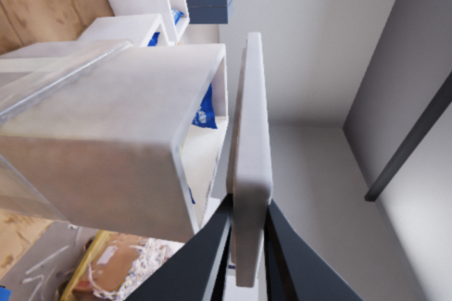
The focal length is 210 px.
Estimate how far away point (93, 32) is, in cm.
44.4
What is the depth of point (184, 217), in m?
0.192
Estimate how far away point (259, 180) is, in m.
0.090
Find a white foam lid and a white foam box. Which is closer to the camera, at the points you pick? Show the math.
White foam lid: pixel (252, 123), depth ≈ 12.0 cm
White foam box: pixel (133, 102), depth ≈ 18.7 cm
Depths: 12.0 < 18.7
Closer to the camera: white foam lid
